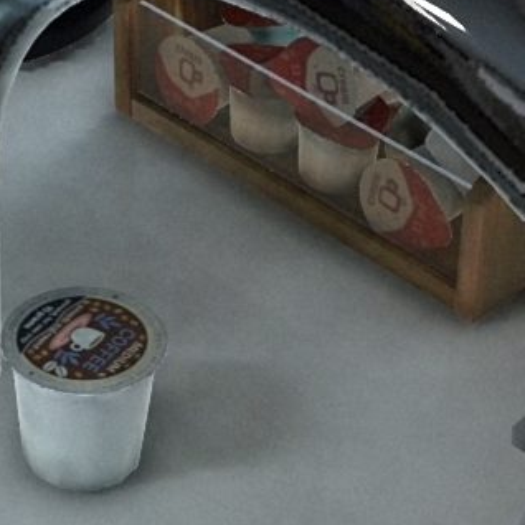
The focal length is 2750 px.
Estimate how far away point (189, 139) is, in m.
0.973
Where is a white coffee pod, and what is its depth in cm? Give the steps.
Position in the image: (58, 367)
Edges: (73, 287), (114, 483)
Size in the image = √((114 - 73)² + (483 - 287)²) = 200 px
Real size ≈ 6.1 cm
Distance from the camera = focal length · real size / size in the image = 2750 · 6.1 / 200 = 83.9 cm
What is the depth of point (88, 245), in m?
0.937
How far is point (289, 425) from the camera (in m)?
0.863
